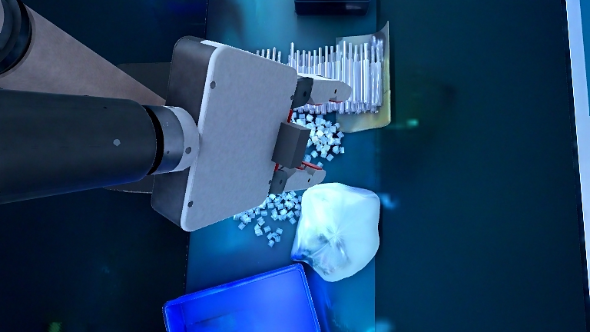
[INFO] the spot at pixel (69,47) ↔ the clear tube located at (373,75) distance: 61.5 cm
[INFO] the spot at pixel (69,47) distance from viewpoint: 60.5 cm
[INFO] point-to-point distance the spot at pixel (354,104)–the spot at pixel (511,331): 54.7 cm
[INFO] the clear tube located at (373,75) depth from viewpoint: 64.4 cm
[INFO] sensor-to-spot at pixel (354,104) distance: 65.6 cm
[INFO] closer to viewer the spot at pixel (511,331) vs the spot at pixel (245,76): the spot at pixel (245,76)
